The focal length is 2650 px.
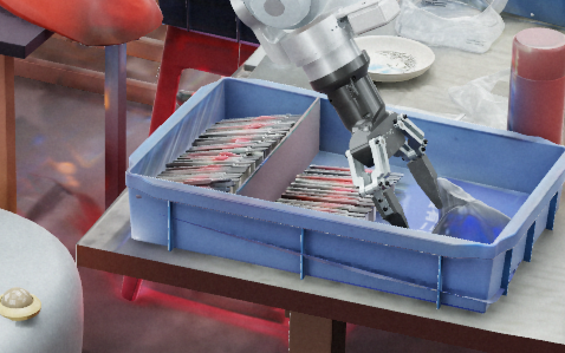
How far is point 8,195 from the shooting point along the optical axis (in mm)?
3816

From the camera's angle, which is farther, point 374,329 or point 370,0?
point 374,329

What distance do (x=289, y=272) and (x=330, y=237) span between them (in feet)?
0.242

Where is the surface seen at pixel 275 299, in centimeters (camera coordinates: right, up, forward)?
(-0.7, -13.0, 280.3)

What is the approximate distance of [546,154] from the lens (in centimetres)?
294.1

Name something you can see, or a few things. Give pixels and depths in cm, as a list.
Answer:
- large clear plastic bag (480,7): 344.0 cm

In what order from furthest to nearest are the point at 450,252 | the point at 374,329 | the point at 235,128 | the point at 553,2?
the point at 374,329
the point at 553,2
the point at 235,128
the point at 450,252

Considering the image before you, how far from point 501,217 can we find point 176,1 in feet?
3.392

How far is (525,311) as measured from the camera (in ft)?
9.062

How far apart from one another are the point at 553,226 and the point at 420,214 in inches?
5.86

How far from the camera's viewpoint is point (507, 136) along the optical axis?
9.682 feet

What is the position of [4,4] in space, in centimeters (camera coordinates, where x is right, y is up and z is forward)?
(-39.0, 24.2, 371.9)

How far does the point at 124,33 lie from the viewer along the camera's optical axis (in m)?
3.667

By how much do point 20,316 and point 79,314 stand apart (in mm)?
172

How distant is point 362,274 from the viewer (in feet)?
9.138

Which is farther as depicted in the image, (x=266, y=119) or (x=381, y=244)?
(x=266, y=119)

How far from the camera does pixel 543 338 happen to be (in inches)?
106.74

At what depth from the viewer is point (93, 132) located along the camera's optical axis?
4526 mm
